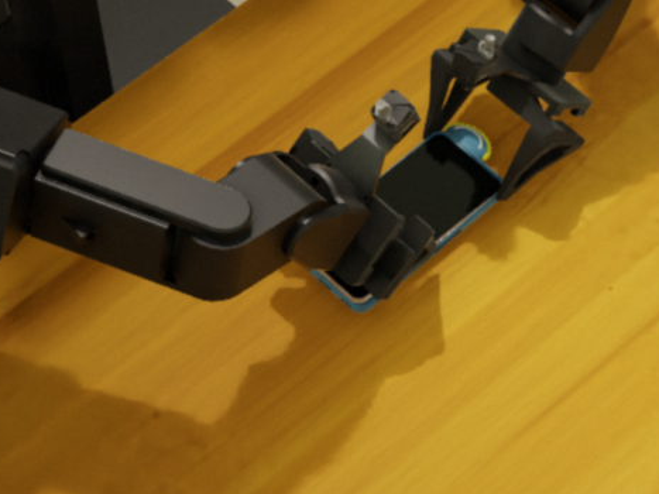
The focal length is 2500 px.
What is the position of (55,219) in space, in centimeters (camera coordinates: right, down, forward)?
(-19.2, -1.9, 176.6)

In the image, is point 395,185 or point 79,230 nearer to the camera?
point 79,230

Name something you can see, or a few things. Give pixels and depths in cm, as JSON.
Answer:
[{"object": "blue phone case", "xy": [467, 141], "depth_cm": 200.1}]

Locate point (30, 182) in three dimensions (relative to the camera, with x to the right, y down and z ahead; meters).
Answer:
(-0.209, -0.045, 1.755)

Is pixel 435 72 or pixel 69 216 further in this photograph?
pixel 435 72

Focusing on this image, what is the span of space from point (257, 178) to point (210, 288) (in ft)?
0.281

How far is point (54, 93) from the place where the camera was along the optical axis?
8.189ft

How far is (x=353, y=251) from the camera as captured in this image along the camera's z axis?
1.859 meters

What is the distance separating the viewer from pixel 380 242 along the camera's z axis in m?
1.849

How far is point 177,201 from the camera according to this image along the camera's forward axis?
1738 mm

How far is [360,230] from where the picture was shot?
1.857m

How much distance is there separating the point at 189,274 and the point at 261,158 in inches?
3.99

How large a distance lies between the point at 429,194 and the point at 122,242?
313mm

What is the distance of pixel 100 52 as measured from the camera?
8.051 feet

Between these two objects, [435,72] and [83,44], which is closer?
[435,72]

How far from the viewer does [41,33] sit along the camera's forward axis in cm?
241.2

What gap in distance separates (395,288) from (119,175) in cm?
25.1

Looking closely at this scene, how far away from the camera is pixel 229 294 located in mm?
1772
